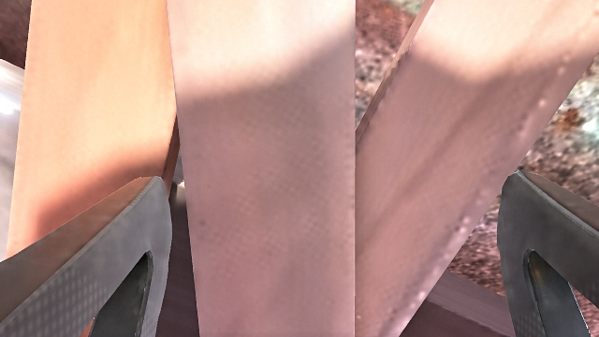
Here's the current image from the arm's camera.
What is the distance between the camera and the spot at pixel (212, 99)?
A. 350mm B. 65mm C. 114mm D. 200mm
C. 114mm
Report the depth value at the spot at pixel (231, 144).
A. 170mm B. 117mm
B. 117mm
Where along the depth axis is the spot at pixel (409, 307), counting from the camera?
A. 69mm B. 319mm C. 149mm
C. 149mm
Along the viewing direction, how far away is the spot at pixel (264, 251)?
A. 67mm B. 127mm
B. 127mm
